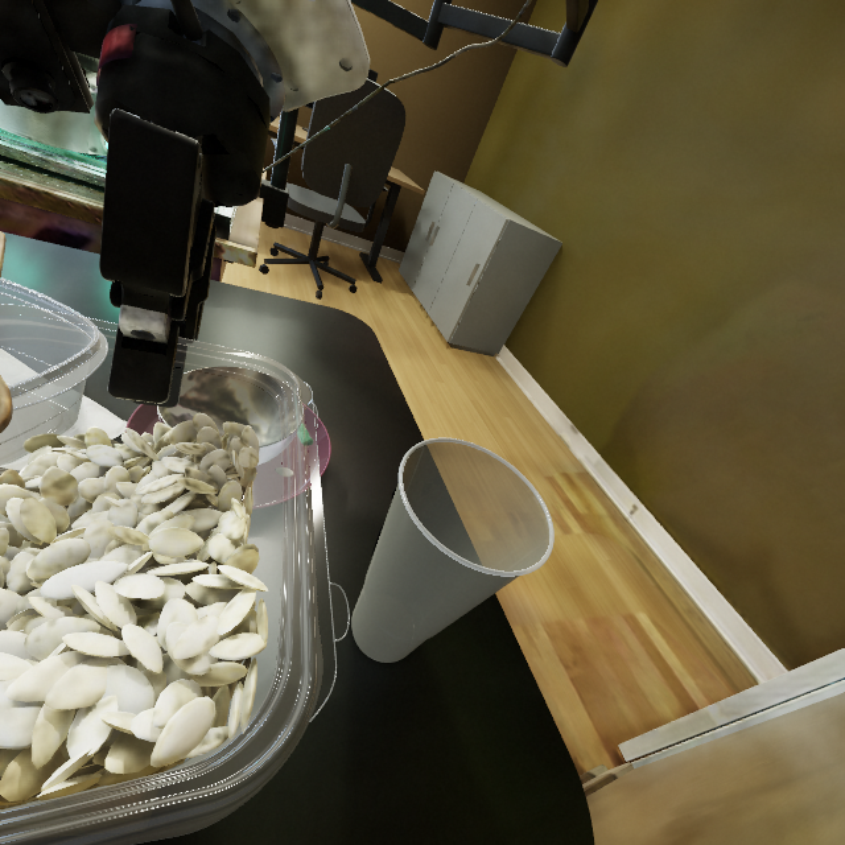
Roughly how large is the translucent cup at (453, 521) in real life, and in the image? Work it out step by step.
Real span ≈ 13.2 cm
Opposite edges: (364, 581), (524, 475)
Span in pixels = √((524 − 364)² + (581 − 475)²) = 192 px
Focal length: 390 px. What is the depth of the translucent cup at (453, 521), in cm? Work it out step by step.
Distance = focal length × real span / span in pixels = 390 × 13.2 / 192 = 26.8 cm
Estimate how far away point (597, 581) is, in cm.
148.3
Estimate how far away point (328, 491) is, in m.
0.408
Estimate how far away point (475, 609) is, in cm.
37.0
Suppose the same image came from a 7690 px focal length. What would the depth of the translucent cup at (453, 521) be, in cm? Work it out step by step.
Distance = focal length × real span / span in pixels = 7690 × 13.2 / 192 = 528.7 cm
